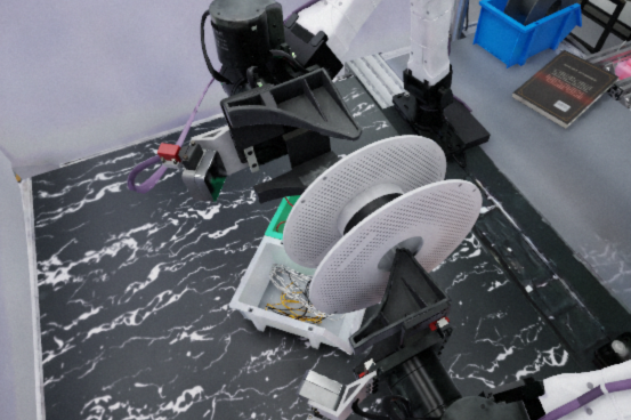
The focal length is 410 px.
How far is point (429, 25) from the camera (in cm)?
63.5
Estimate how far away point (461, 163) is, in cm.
82.5
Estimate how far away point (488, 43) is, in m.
1.055
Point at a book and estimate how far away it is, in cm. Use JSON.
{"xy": [543, 94], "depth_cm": 93.9}
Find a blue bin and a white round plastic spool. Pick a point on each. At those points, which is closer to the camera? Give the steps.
Blue bin: pixel (519, 46), depth ≈ 98.6 cm
White round plastic spool: pixel (395, 188), depth ≈ 42.5 cm
Comparison: 42.5 < 98.6
Closer to the camera: white round plastic spool
